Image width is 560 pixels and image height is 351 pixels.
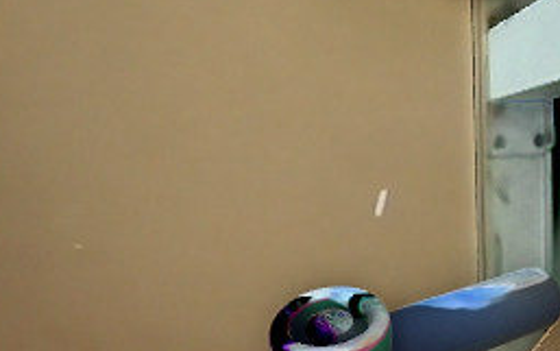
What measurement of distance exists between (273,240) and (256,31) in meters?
0.11

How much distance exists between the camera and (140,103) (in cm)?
25.6

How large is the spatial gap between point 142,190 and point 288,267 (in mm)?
84

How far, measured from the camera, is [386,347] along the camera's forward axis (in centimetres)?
20.3

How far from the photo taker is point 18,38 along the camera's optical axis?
0.833 feet

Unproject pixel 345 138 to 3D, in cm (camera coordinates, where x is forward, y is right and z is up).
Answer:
(25.9, 3.8, 1.9)

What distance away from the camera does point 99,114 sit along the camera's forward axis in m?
0.26

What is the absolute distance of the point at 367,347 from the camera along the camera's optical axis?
0.633 ft

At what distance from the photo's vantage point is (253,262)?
0.26 metres

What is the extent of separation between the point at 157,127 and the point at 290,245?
0.295 ft

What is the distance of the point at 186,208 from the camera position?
10.10 inches

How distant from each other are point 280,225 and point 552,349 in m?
0.17

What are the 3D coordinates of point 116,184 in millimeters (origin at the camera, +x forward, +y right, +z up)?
(255, -78, -6)

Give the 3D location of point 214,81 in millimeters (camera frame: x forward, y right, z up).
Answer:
(257, -30, 46)

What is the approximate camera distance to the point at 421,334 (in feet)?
0.71

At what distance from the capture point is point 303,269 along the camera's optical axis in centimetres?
25.8
